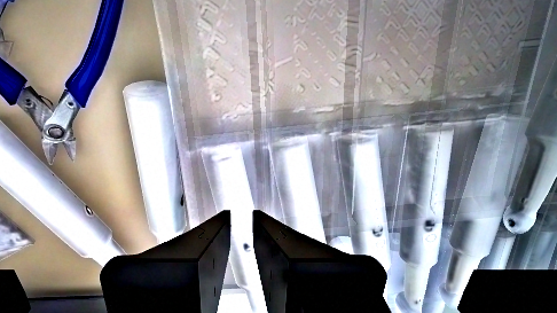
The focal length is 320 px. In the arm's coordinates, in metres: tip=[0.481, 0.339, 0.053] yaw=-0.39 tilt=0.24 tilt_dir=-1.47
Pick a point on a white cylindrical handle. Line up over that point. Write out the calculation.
White cylindrical handle: at (1, 153)
Where the gripper would land: (230, 148)
Gap right in the image ≈ -0.149 m
Gap up in the image ≈ 0.004 m
Image right, in the arm's axes = (cos(yaw), sin(yaw)) = (cos(-0.39), sin(-0.39)) = (0.925, -0.380)
Image up, in the arm's axes = (-sin(yaw), cos(yaw)) = (0.380, 0.925)
Move = gap right · image right + gap up · image up = -0.149 · (0.925, -0.380) + 0.004 · (0.380, 0.925) = (-0.136, 0.060) m
Target = tip + move = (0.481, 0.339) + (-0.136, 0.060) = (0.345, 0.399) m
Length of the move = √((-0.136)² + 0.060²) = 0.149 m
Lined up before the move (within 0.02 m)? 0.149 ≥ 0.02, so no
